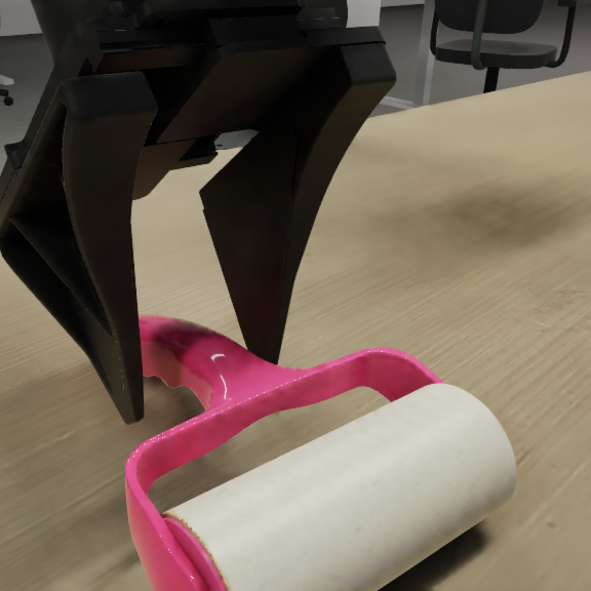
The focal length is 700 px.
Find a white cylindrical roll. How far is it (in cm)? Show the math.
Location: (354, 523)
Endpoints: (316, 439), (386, 584)
Apparent span = √((386 − 316)² + (584 − 439)²) = 161 px
Physical span ≈ 4.1 cm
Distance = focal length × physical span ÷ apparent span = 700 × 4.1 ÷ 161 = 17.8 cm
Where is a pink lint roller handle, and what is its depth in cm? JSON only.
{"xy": [231, 400], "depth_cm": 20.9}
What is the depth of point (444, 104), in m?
0.791
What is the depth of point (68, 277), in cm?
22.1
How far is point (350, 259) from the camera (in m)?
0.405
